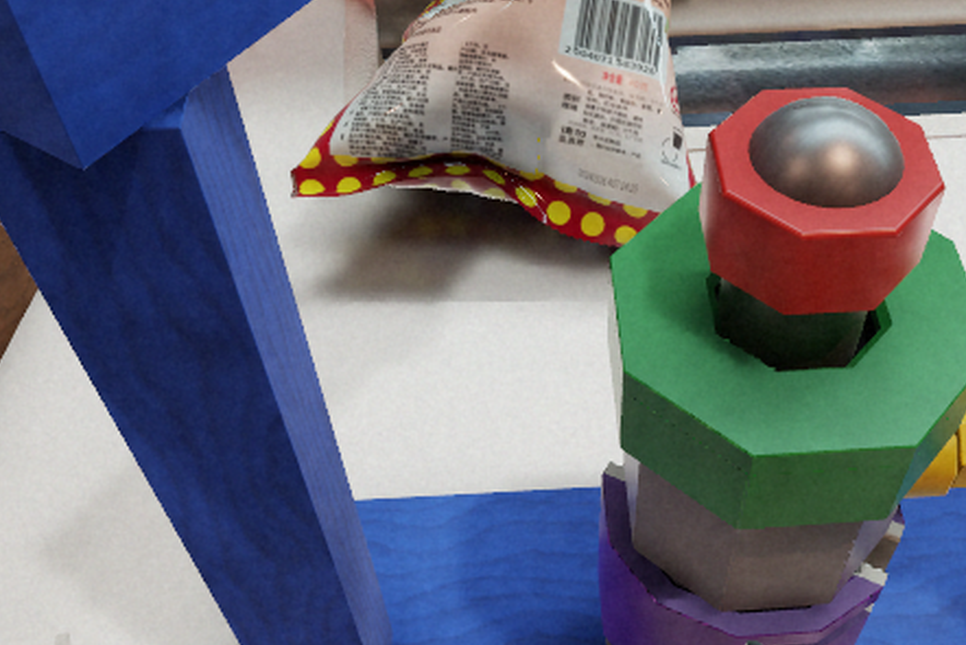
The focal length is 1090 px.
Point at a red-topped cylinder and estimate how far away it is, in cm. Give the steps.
Pixel: (809, 274)
Opposite edges: (703, 233), (933, 223)
Size in the image = sqrt((933 - 703)**2 + (233 - 223)**2) = 230 px
Real size ~ 3.4 cm
Depth = focal length * real size / size in the image = 1090 * 3.4 / 230 = 16.1 cm
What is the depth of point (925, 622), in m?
0.307
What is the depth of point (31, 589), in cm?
31.4
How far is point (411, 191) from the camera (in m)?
0.421
